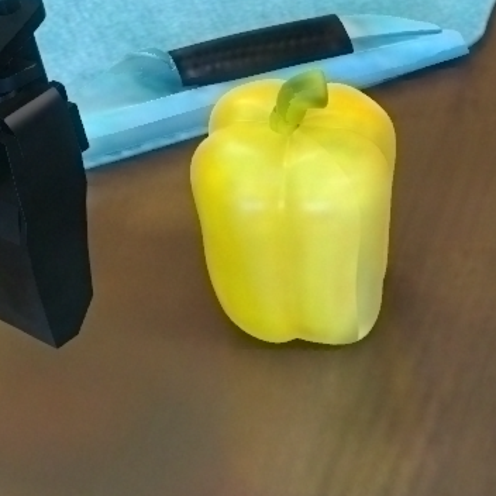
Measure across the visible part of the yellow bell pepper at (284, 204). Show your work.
Physical span ≈ 4.5 cm
Endpoints: (194, 202), (389, 207)
Span in the image = √((389 - 194)² + (207 - 202)²) = 195 px
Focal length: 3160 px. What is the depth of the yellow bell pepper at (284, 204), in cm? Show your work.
Depth = focal length × physical span / span in the image = 3160 × 4.5 / 195 = 72.9 cm
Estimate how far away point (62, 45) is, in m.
0.833
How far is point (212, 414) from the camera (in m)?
0.725
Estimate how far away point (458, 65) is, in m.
0.818
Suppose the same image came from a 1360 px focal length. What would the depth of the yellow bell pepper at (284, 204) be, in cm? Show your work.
Depth = focal length × physical span / span in the image = 1360 × 4.5 / 195 = 31.4 cm
